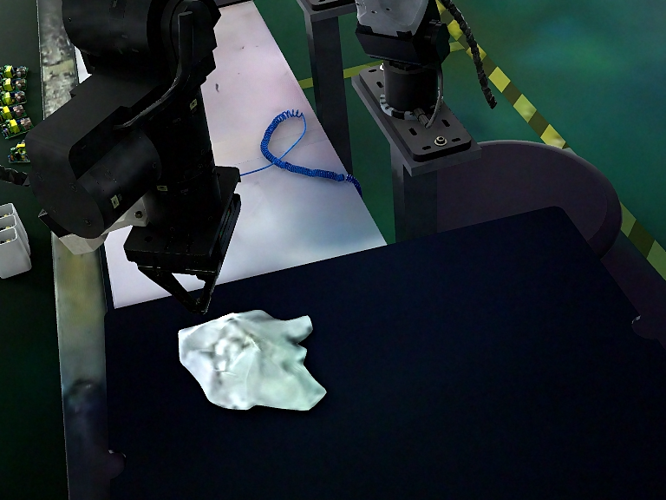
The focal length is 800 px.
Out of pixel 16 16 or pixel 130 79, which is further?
pixel 16 16

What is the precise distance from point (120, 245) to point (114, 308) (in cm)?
10.1

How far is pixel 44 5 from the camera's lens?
4.608 feet

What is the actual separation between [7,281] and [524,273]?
1.900 feet

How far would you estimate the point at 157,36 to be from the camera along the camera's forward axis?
46.7 cm

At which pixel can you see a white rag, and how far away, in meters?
[244,363], 0.750 meters

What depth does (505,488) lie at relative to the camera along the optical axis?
0.641 meters

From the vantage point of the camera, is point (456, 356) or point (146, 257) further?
point (456, 356)

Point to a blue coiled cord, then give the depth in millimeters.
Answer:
[297,168], 974 millimeters

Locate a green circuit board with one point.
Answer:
(24, 123)

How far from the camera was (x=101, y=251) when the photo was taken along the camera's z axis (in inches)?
35.99

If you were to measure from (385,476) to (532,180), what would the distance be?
834mm

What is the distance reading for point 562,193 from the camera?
1.343 metres

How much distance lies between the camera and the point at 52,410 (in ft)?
2.538

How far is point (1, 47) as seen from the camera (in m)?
1.347

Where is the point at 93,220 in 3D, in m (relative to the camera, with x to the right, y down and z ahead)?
(-0.145, -0.018, 0.482)

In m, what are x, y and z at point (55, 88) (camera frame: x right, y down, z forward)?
(-0.413, -0.240, 1.187)

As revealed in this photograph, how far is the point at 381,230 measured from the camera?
201.2 centimetres

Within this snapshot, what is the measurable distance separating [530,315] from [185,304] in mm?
336

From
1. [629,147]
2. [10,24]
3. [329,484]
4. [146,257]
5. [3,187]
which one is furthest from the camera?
[629,147]
